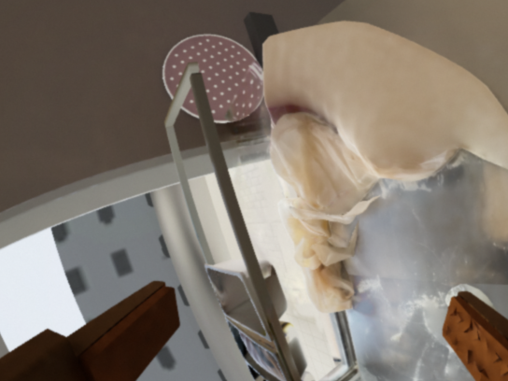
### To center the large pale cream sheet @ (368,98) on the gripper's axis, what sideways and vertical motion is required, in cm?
right 9.7 / up 16.8

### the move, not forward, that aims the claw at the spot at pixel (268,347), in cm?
left 7.2 / down 27.2

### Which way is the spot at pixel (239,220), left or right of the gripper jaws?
left

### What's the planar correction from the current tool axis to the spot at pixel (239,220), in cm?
left 11.0 / down 3.5

